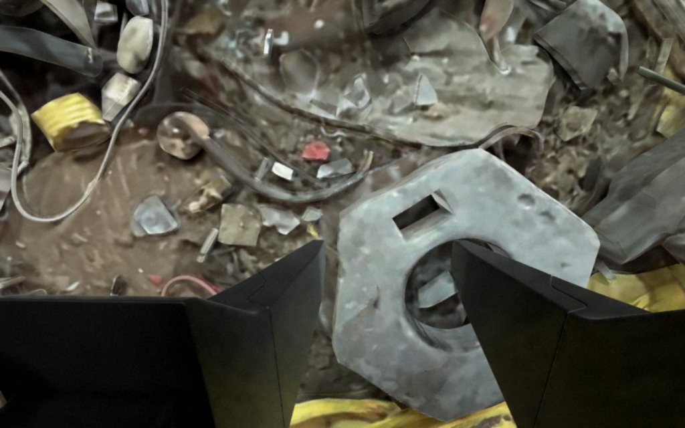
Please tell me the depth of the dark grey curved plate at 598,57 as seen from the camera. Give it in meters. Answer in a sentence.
From the viewpoint of this photo, the dark grey curved plate at 598,57 is 0.197 m away.
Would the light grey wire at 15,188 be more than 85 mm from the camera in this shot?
Yes
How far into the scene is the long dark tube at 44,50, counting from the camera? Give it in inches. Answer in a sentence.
From where the picture was taken, the long dark tube at 44,50 is about 7.2 in away.
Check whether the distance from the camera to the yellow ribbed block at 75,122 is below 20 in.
Yes
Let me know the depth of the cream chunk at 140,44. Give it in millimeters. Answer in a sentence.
The z-distance from the camera to the cream chunk at 140,44 is 198 mm.
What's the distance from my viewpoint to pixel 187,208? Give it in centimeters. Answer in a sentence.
Along the camera's viewing axis, pixel 187,208 is 21.6 cm out.
